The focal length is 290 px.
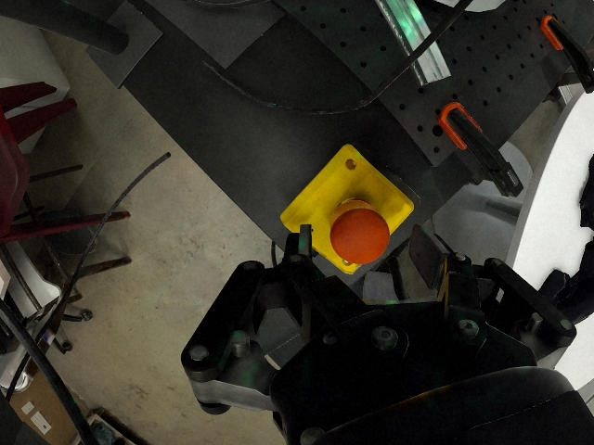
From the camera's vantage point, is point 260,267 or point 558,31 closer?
point 260,267

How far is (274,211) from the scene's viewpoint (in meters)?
0.270

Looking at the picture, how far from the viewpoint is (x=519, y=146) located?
0.998m

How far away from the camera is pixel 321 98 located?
242 mm

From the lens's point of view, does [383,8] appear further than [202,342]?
Yes

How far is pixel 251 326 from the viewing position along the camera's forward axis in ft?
0.329

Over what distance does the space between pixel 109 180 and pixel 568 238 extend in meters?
1.550

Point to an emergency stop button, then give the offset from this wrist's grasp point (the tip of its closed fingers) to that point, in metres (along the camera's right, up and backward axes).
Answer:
[359, 244], offset (-0.001, -0.005, -0.001)

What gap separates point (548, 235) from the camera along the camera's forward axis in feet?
1.220

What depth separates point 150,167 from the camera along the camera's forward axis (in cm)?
25.3

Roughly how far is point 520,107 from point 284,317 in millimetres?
548

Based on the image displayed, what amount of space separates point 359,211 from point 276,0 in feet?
0.683

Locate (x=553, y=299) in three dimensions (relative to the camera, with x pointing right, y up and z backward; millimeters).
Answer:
(488, -147, -382)

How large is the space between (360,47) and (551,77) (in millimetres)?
247

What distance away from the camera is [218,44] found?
0.750ft

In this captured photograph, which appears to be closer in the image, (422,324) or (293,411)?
(293,411)

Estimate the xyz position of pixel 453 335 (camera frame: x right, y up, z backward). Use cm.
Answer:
(4.3, -3.1, -6.7)

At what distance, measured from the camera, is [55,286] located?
78.0cm
